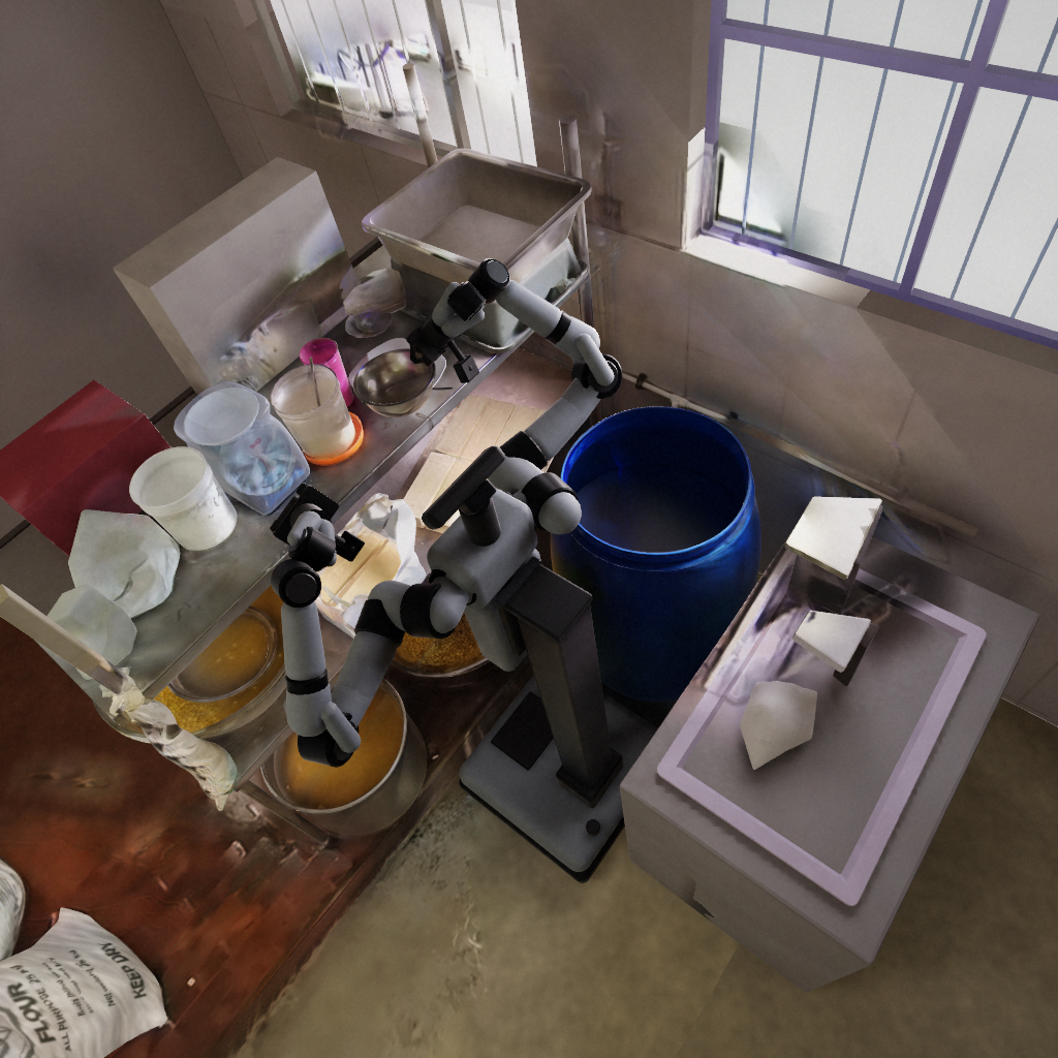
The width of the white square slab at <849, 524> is 13 centimeters.
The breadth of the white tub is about 14 centimeters.
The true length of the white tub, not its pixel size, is 21 centimeters.
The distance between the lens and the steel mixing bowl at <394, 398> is 161 centimeters.
